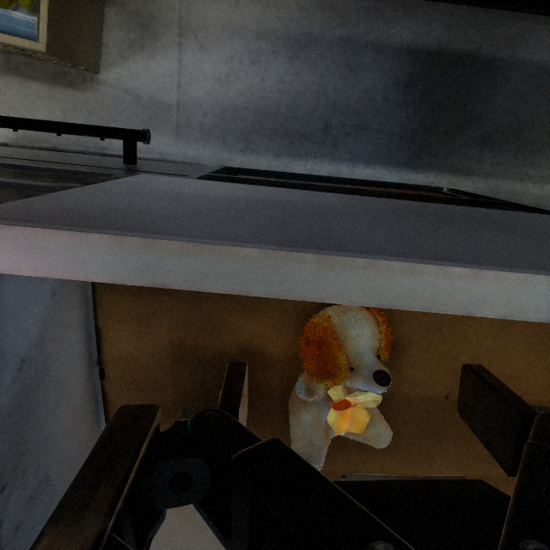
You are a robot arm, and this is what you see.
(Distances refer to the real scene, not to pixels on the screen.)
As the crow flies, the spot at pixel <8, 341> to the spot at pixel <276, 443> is 8.4cm.
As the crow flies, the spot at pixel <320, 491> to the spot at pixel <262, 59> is 61.1cm.
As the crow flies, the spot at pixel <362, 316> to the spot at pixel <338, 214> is 4.4cm.
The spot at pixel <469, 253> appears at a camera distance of 10.9cm.
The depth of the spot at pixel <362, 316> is 16.7cm.
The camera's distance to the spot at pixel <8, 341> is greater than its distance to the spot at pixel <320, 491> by 4.0cm.
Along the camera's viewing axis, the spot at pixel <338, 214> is 15.6cm out.
